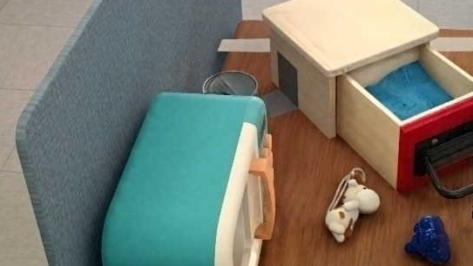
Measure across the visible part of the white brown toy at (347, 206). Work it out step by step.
Physical size ≈ 5.9 cm
Edge pixels: (327, 228), (366, 187)
Size in the image = √((366 - 327)² + (228 - 187)²) = 57 px
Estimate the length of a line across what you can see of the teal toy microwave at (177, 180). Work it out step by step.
Physical size ≈ 14.0 cm
Edge pixels: (120, 180), (273, 180)
Size in the image = 273 - 120 = 153 px
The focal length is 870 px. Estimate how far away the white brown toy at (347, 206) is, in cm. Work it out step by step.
Distance = focal length · physical size / size in the image = 870 · 5.9 / 57 = 90.1 cm
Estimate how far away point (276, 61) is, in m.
1.055
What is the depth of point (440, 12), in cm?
239.2
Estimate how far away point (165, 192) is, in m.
0.721
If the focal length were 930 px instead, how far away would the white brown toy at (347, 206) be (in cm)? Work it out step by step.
Distance = focal length · physical size / size in the image = 930 · 5.9 / 57 = 96.3 cm
